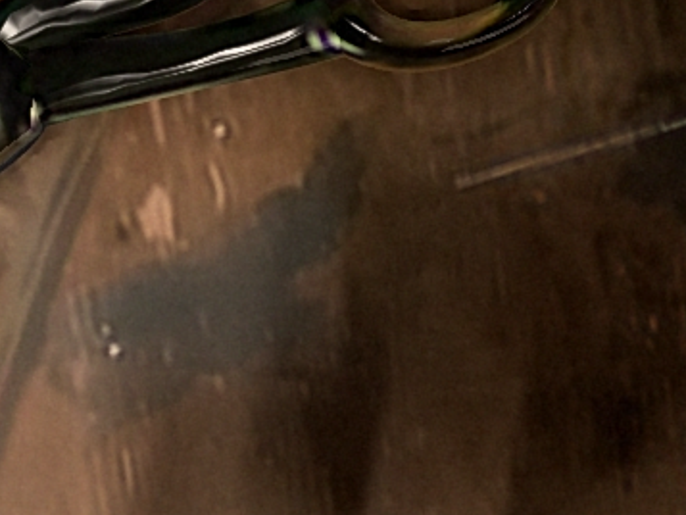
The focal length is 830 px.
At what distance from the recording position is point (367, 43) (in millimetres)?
149

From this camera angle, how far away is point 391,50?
0.491 ft

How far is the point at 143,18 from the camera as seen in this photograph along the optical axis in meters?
0.157

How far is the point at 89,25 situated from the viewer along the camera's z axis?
157 millimetres

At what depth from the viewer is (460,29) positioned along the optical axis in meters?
0.148

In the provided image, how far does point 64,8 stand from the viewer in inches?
6.09

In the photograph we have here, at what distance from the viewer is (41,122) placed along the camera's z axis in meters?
0.157

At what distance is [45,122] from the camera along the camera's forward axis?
15.8 centimetres

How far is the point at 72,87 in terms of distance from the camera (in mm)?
154

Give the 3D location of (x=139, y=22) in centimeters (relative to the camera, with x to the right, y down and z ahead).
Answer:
(-3.8, -4.3, 15.8)
